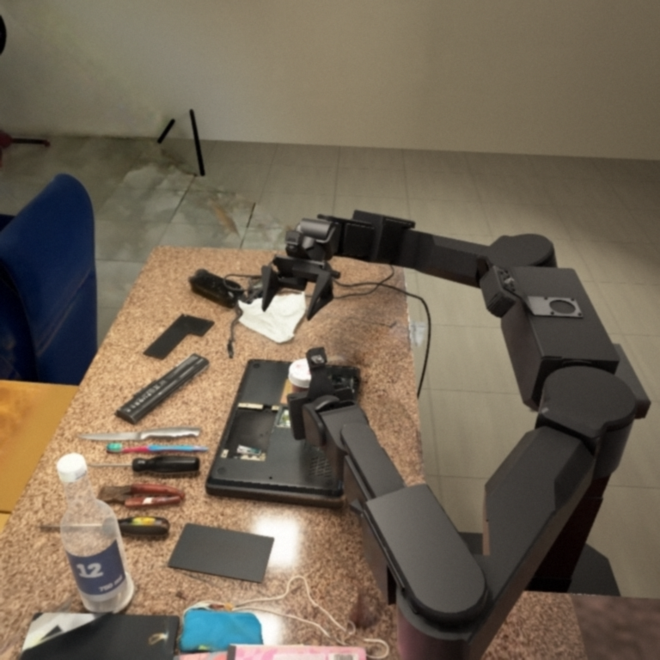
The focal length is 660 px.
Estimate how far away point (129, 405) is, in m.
1.231
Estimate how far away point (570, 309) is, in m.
1.035
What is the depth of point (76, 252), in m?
2.280
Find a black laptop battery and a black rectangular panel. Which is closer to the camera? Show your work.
Black laptop battery: at (150, 400), depth ~ 124.2 cm
Black rectangular panel: at (254, 549), depth ~ 100.2 cm
Comparison: 100.2 < 124.2
Closer: black rectangular panel
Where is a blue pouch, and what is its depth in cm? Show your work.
Pixel: (195, 633)
Edge pixels: (182, 626), (262, 626)
Span in pixels = 262 - 182 = 80 px
Physical span ~ 10.8 cm
Distance = focal length * physical span / span in pixels = 660 * 10.8 / 80 = 89.1 cm
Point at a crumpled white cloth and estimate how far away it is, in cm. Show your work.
Pixel: (285, 309)
Edge pixels: (242, 323), (303, 315)
Span in pixels = sqrt((303 - 242)**2 + (323 - 315)**2) = 62 px
Physical span ~ 13.8 cm
Distance = focal length * physical span / span in pixels = 660 * 13.8 / 62 = 146.9 cm
